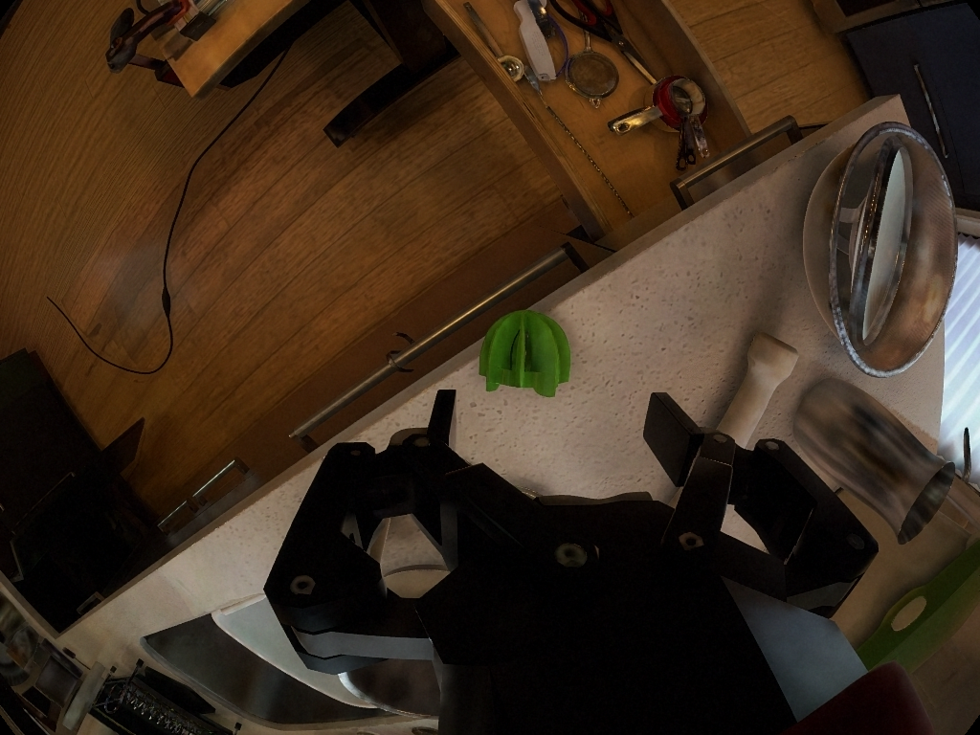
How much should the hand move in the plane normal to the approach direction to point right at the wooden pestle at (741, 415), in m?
right 0.173, then down 0.062
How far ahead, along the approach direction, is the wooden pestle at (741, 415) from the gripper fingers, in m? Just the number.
0.092
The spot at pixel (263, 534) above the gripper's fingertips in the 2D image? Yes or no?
No
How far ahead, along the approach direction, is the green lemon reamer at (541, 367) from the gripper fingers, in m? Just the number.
0.077
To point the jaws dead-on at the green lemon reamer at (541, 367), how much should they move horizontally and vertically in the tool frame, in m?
right 0.007, then down 0.015
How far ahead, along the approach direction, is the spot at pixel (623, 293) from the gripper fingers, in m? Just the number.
0.121
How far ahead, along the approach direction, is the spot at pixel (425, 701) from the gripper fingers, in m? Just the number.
0.036
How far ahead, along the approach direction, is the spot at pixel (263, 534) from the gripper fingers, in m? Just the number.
0.121
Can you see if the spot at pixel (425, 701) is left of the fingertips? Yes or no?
Yes
